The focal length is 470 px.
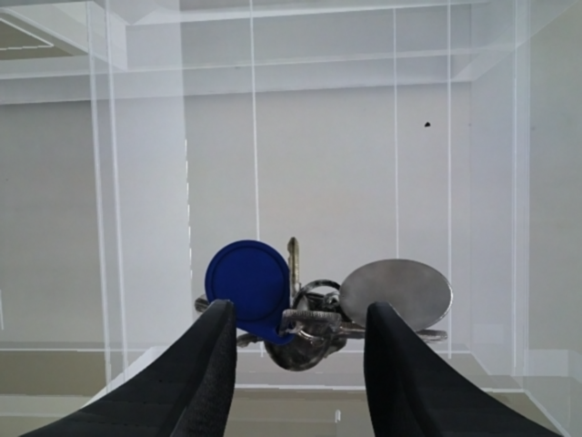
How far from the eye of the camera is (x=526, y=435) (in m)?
0.066

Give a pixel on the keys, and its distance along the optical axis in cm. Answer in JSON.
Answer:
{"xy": [245, 268], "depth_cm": 17.1}

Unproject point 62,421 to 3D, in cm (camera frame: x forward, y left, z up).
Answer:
(6.9, 3.4, -3.0)

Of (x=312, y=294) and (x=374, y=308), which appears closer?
(x=374, y=308)

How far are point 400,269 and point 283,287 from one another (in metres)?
0.042

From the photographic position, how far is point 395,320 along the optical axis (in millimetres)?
108

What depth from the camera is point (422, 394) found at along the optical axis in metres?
0.079

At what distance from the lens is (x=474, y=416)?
72 millimetres

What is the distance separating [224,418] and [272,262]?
2.69 inches

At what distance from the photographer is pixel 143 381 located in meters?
0.083

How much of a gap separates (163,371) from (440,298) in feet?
0.367

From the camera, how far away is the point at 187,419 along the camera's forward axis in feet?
0.246

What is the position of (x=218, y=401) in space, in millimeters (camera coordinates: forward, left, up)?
(103, 16, -40)

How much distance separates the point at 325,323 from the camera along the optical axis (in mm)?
160

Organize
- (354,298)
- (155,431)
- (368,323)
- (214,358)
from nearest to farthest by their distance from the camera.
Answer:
(155,431), (214,358), (368,323), (354,298)

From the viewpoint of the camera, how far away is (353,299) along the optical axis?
16.3cm

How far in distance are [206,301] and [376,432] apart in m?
0.085

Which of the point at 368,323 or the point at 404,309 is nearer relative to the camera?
the point at 368,323
